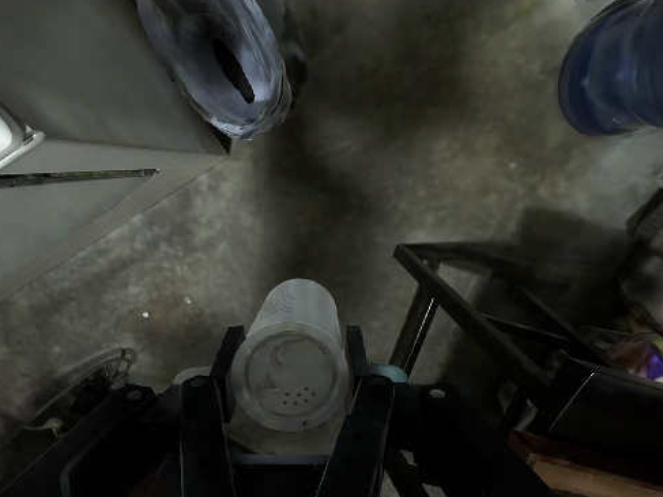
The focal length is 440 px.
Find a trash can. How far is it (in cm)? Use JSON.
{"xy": [185, 30], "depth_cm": 90.0}
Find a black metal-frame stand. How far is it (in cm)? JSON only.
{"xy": [591, 395], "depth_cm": 50.6}
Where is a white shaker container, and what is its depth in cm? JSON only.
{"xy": [279, 305], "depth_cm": 17.9}
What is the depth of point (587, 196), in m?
1.129
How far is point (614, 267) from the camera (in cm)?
119.2
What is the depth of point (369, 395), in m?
0.136
